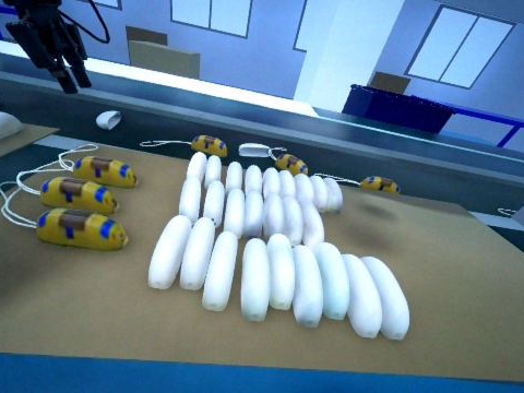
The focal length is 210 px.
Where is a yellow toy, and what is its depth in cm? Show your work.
Location: (94, 228)
Edges: (51, 244), (65, 208)
Apparent span = √((65 - 51)² + (244 - 208)²) = 39 px
Physical span ≈ 4.5 cm
Depth = focal length · physical span / apparent span = 210 · 4.5 / 39 = 24.2 cm
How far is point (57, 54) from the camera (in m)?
0.35
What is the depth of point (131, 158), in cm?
42.4
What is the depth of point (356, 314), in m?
0.23
